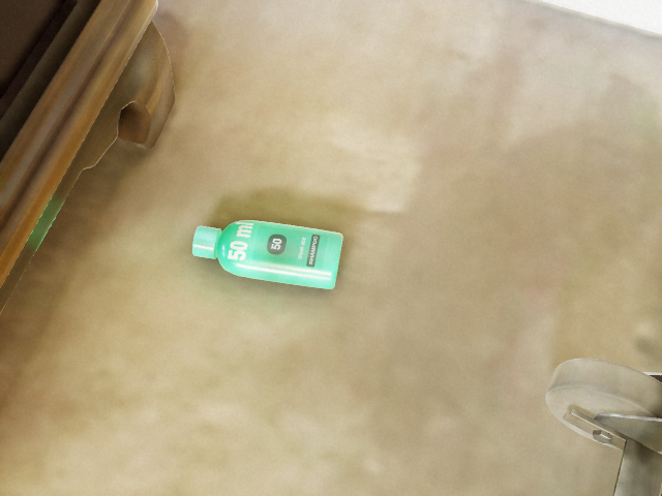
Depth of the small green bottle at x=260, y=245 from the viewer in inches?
approx. 18 inches
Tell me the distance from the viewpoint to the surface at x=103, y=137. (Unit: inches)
approx. 17 inches
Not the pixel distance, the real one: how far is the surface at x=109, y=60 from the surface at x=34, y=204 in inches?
approx. 4 inches
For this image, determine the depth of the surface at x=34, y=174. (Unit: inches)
approx. 14 inches
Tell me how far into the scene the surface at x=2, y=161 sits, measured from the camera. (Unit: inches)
approx. 14 inches
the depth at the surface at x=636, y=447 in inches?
approx. 15 inches
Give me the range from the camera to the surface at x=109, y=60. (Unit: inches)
approx. 16 inches
